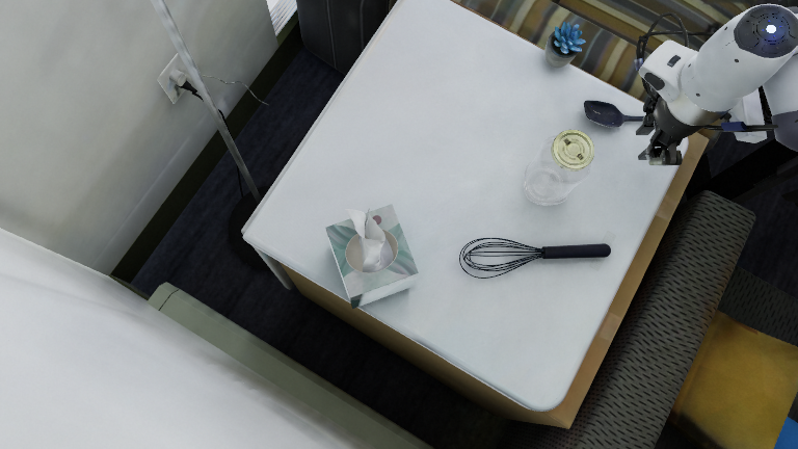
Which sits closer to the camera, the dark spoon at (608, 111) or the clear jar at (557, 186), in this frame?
The clear jar
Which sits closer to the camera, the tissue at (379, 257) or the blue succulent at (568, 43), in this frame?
The tissue
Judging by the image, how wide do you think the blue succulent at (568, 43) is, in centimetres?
7.7cm
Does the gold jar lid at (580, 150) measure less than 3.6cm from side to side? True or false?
False
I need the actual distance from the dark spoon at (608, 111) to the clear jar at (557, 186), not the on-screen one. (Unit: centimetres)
25.4cm
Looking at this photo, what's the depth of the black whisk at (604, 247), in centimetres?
107.8cm
